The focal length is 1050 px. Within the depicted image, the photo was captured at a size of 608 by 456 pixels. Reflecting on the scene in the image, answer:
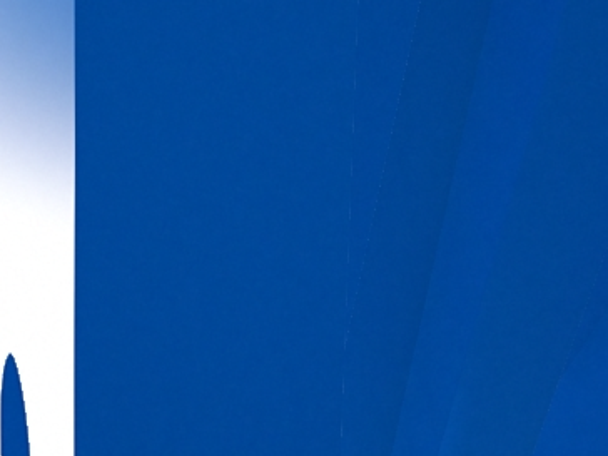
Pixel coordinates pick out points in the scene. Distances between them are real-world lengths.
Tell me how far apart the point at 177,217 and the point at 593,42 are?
0.153 meters

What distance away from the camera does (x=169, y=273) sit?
0.129 metres

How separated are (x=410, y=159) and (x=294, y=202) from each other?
0.517ft

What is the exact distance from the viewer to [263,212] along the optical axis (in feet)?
0.434

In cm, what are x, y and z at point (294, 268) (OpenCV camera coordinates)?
(-0.1, 0.5, 13.5)

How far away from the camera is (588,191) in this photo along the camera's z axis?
28.0 cm

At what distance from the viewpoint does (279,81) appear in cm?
13.0

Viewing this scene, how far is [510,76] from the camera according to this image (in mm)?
264

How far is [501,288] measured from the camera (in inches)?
11.49

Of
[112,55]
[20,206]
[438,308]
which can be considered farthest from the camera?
[438,308]

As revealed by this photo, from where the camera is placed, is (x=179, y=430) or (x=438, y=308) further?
(x=438, y=308)

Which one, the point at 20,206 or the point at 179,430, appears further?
the point at 20,206

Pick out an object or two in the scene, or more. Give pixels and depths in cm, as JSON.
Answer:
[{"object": "blue slab", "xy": [503, 296], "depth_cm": 29.4}]

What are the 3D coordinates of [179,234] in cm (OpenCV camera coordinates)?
(-1.5, 0.1, 12.8)

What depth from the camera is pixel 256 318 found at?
0.442 feet

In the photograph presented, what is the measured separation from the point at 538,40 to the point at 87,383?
16.1 cm

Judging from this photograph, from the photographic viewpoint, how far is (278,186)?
13.2 centimetres

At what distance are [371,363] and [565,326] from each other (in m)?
0.059
